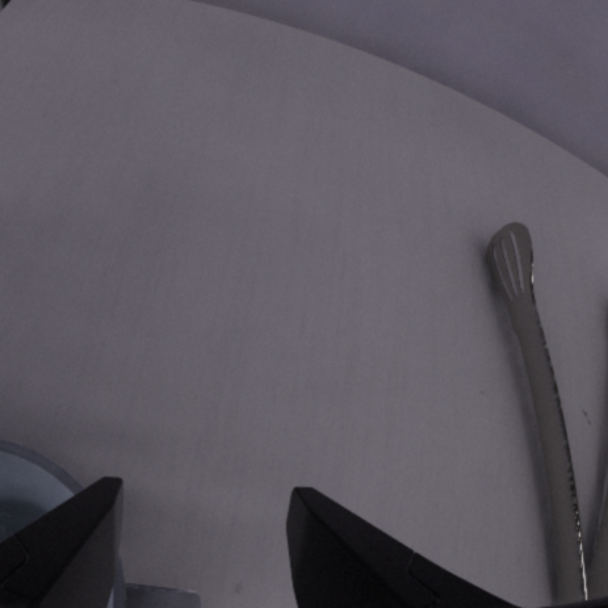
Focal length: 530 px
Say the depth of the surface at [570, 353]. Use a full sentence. Measured from the camera, the surface at [570, 353] is 358mm away.
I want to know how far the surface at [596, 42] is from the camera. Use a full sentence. Relative to the camera, the surface at [596, 42] sits at a depth of 410mm.
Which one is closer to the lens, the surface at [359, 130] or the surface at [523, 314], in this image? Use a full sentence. Looking at the surface at [359, 130] and the surface at [523, 314], the camera sits closer to the surface at [523, 314].
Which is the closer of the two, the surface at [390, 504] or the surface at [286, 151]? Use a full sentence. Between the surface at [390, 504] and the surface at [286, 151], the one closer to the camera is the surface at [390, 504].
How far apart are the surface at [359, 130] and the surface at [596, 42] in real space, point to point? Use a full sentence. In the real scene, the surface at [359, 130] and the surface at [596, 42] are separated by 268mm, point to point.
